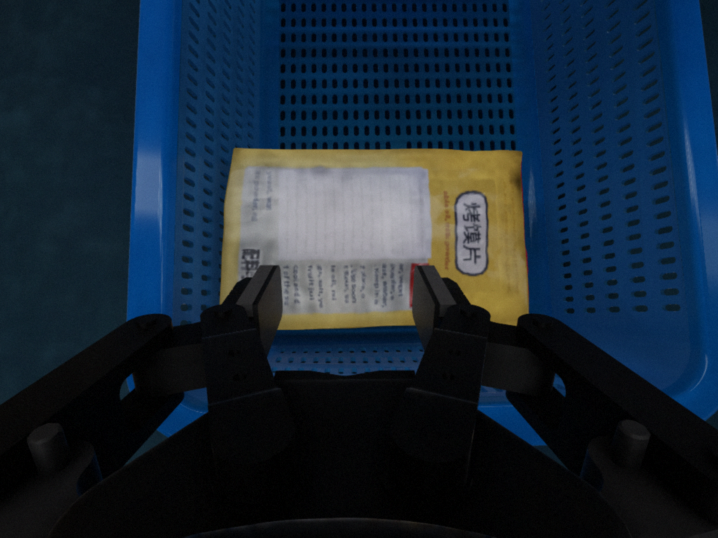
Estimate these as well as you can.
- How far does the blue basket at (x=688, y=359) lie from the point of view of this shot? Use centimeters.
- Roughly 18.5 centimeters
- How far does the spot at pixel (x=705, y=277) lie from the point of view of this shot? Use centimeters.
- Roughly 18.3 centimeters
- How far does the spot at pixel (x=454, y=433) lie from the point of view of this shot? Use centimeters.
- Roughly 6.1 centimeters
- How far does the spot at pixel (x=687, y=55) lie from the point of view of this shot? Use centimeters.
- Roughly 19.4 centimeters
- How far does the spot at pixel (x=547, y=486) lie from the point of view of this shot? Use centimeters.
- Roughly 6.2 centimeters
